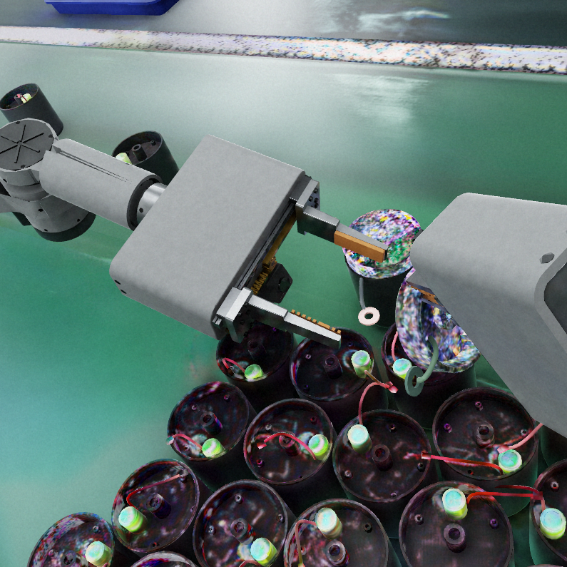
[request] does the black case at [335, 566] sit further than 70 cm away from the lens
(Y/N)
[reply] N
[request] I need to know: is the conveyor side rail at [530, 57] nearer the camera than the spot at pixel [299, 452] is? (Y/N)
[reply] N
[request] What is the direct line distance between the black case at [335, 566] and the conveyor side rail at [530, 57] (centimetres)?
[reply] I get 72.8 cm.
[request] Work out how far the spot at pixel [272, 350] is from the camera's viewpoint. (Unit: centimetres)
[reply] Its depth is about 58.3 cm.
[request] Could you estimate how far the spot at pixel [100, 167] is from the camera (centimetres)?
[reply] About 46.9 cm from the camera.
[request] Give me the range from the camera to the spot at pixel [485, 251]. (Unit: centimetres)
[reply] Roughly 24.4 cm.
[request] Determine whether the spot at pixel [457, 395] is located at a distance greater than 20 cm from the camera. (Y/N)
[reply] Y
